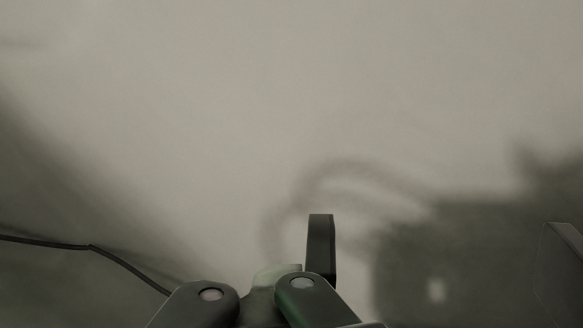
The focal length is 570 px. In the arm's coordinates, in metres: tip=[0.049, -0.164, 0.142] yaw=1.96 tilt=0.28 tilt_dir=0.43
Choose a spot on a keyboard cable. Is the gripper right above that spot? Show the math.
Keyboard cable: pixel (14, 239)
Going straight down, the gripper lands at: (394, 94)
Gap right in the picture ≈ -0.183 m
Gap up in the picture ≈ -0.080 m
Picture right, in the arm's axes = (cos(yaw), sin(yaw)) = (cos(1.96), sin(1.96)) = (-0.379, 0.925)
Picture up, in the arm's axes = (-sin(yaw), cos(yaw)) = (-0.925, -0.379)
Move = gap right × picture right + gap up × picture up = -0.183 × (-0.379, 0.925) + (-0.080) × (-0.925, -0.379) = (0.143, -0.139) m
Target = tip + move = (0.049, -0.164) + (0.143, -0.139) = (0.192, -0.303) m
Length of the move = √(0.143² + (-0.139)²) = 0.199 m
Lined up (within 0.02 m)? 0.199 ≥ 0.02, so no
